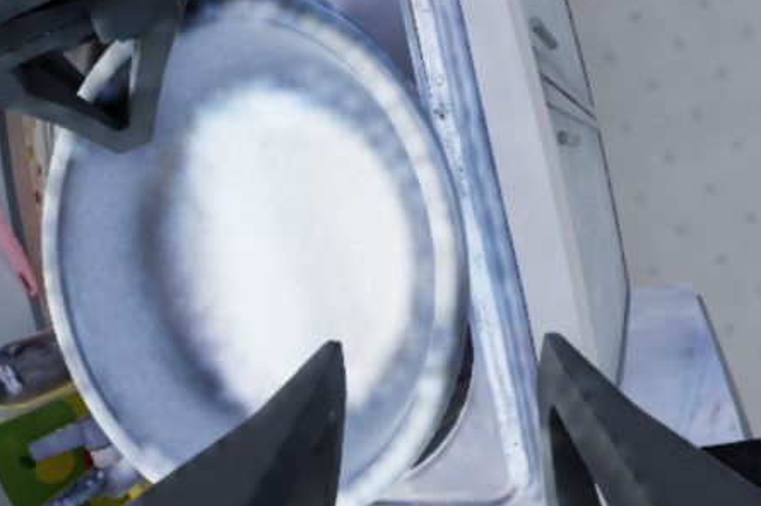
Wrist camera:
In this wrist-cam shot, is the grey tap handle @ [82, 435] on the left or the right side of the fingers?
Going by the photo, left.
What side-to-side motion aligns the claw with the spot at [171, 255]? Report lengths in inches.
4.3 inches to the left.
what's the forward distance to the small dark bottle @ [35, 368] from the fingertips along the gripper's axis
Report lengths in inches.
About 7.1 inches.
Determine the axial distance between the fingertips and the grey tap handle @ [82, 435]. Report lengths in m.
0.138 meters more.
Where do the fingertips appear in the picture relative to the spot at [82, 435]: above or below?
The fingertips appear above the spot at [82, 435] in the picture.
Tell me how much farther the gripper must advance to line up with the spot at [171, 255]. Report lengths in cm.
9.2 centimeters from the fingertips.
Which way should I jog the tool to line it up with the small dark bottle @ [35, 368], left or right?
Pretty sure it's left.
